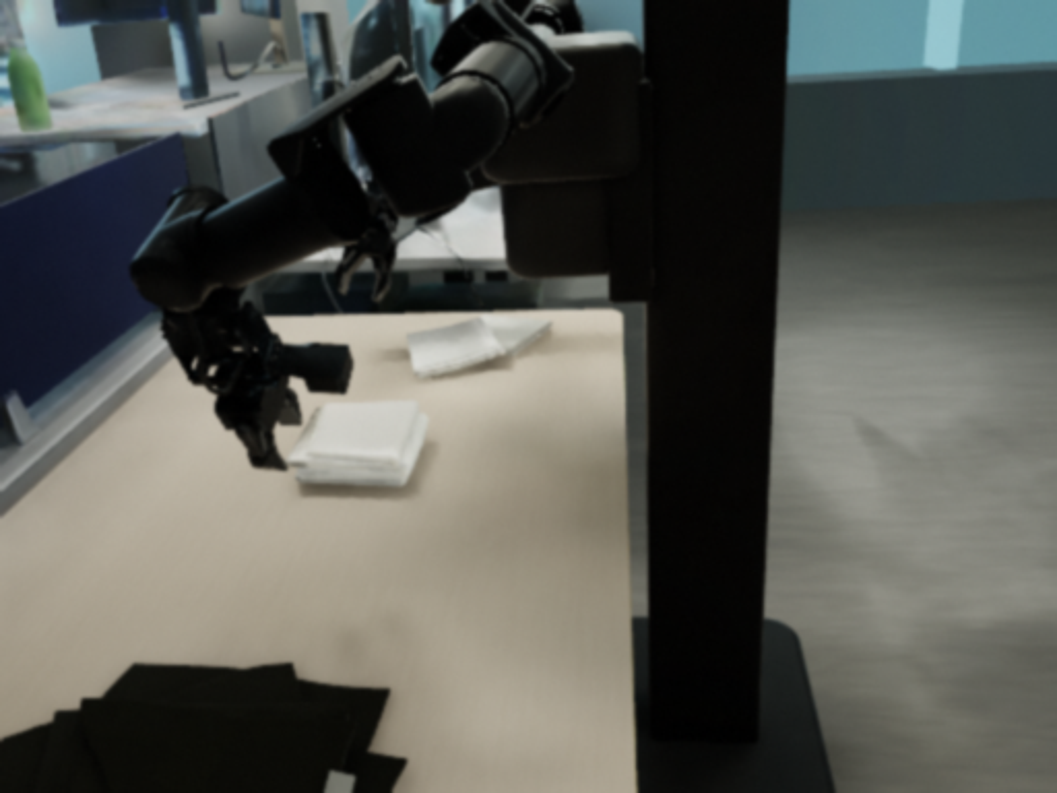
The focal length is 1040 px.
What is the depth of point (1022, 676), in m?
2.146
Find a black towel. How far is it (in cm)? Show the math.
Position in the image: (308, 713)
Endpoints: (173, 705), (348, 716)
Size in the image = √((348 - 173)² + (716 - 705)²) = 175 px
Real size ≈ 17.5 cm
Distance = focal length × real size / size in the image = 1040 × 17.5 / 175 = 104.0 cm
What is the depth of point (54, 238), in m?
1.656
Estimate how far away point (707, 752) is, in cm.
170.2
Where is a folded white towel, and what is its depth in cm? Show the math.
Position in the image: (449, 345)
Endpoints: (410, 356), (495, 338)
Size in the image = √((495 - 410)² + (356 - 338)²) = 87 px
Real size ≈ 15.8 cm
Distance = focal length × real size / size in the image = 1040 × 15.8 / 87 = 188.9 cm
